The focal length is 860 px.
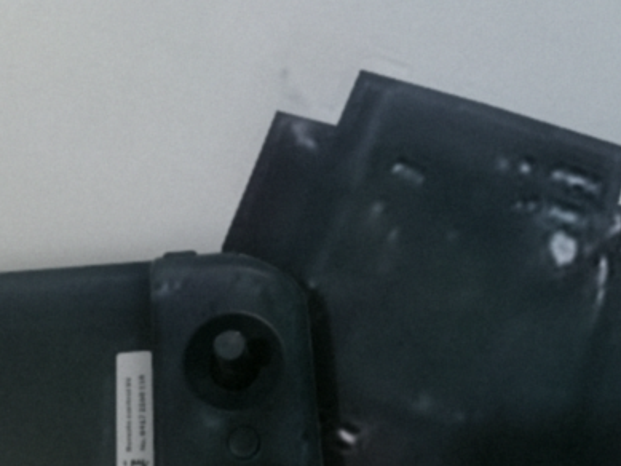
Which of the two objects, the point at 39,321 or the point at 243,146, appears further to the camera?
the point at 243,146

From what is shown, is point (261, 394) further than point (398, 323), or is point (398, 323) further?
point (398, 323)

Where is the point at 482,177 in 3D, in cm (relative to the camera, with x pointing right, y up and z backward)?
(6.1, 2.0, -30.2)

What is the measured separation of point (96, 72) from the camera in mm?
316

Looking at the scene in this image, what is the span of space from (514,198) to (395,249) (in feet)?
0.156

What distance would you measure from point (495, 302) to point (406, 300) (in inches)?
1.18

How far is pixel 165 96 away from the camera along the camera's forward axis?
31.3 centimetres

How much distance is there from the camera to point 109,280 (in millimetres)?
269

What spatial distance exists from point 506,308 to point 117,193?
0.453 ft

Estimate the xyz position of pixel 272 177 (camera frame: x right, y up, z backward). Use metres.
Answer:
(-0.013, 0.019, -0.300)

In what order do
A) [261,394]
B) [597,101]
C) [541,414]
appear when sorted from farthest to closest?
[597,101], [541,414], [261,394]

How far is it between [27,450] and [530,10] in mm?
240

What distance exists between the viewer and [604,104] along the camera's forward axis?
1.037 ft

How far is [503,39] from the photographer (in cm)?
32.7

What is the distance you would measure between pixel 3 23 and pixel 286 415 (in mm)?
189

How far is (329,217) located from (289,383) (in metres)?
0.071

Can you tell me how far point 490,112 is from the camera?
31.3cm

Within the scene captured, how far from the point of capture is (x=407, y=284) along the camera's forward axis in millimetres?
286

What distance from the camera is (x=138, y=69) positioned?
31.7 centimetres

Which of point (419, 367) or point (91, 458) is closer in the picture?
point (91, 458)

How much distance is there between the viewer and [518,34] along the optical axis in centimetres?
32.8

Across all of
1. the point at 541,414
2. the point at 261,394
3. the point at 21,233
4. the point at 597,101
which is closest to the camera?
the point at 261,394

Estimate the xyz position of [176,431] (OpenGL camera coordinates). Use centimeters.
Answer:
(-3.7, -5.5, -23.7)
